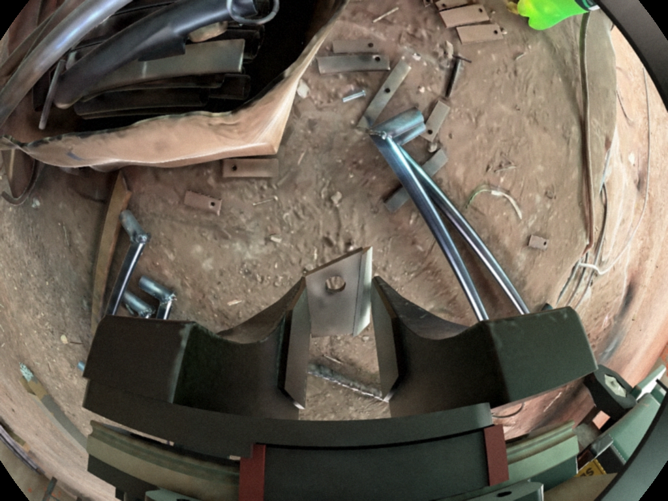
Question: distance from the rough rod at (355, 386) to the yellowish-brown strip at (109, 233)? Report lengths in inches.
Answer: The vector from the rough rod at (355, 386) to the yellowish-brown strip at (109, 233) has a length of 17.0 in.

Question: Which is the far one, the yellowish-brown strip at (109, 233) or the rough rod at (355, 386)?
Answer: Ranking the yellowish-brown strip at (109, 233) and the rough rod at (355, 386) by depth, the farther comes out as the rough rod.

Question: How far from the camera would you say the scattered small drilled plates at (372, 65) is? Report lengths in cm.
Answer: The distance from the camera to the scattered small drilled plates at (372, 65) is 24.4 cm.

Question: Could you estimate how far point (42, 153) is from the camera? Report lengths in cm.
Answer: In this image, the depth of point (42, 153) is roughly 12.1 cm.

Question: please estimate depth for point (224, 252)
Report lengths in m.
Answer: The camera is separated from point (224, 252) by 0.317 m.

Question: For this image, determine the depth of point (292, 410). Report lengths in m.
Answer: The camera sees point (292, 410) at a depth of 0.096 m.

